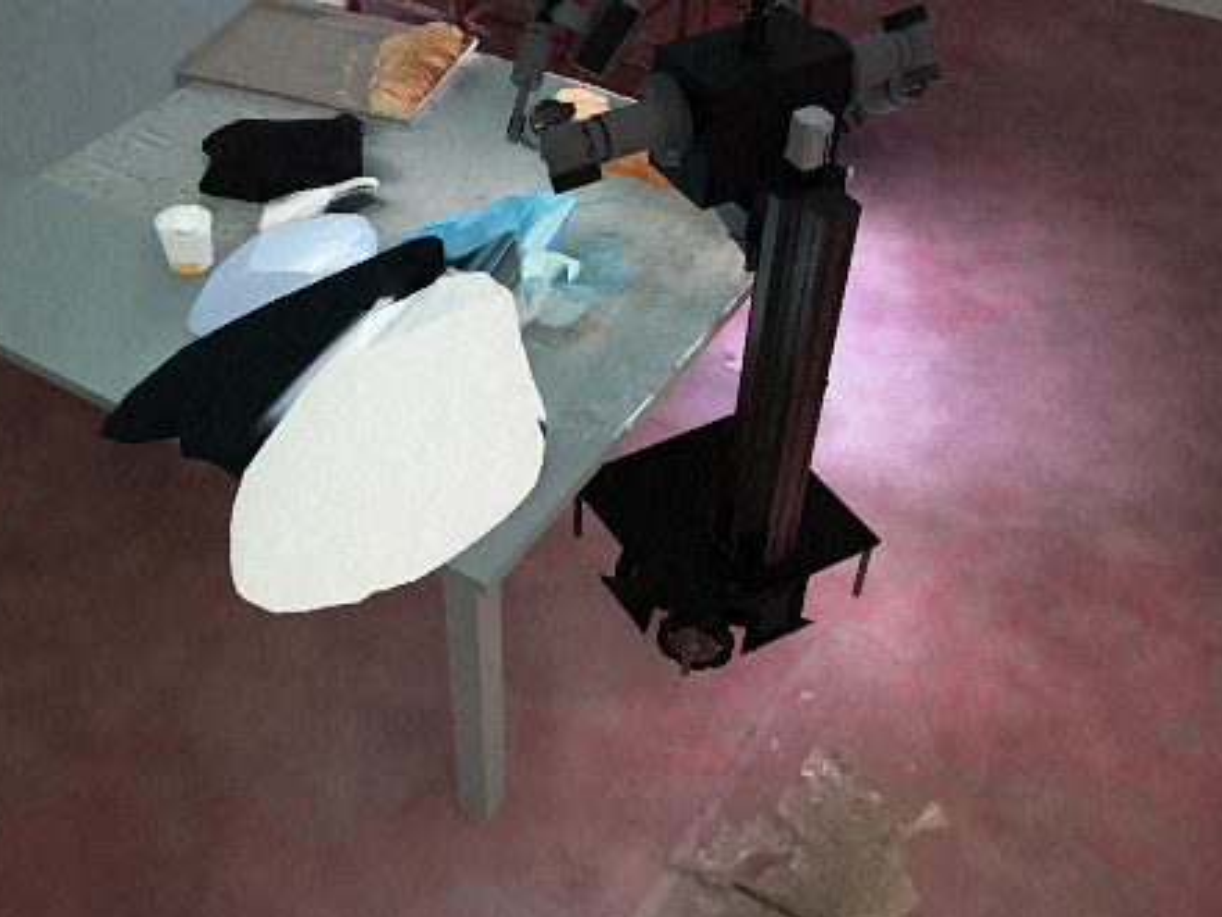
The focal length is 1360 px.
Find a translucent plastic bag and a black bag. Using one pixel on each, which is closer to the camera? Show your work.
Translucent plastic bag: pixel (569, 308), depth ~ 256.7 cm
Black bag: pixel (286, 156), depth ~ 288.0 cm
Comparison: 256.7 < 288.0
Answer: translucent plastic bag
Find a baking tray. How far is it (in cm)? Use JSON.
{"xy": [272, 37], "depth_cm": 343.8}
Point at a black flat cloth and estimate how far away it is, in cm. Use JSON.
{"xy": [223, 403], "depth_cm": 225.8}
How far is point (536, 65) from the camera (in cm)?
253.4
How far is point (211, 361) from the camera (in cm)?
233.6
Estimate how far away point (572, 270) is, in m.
2.67
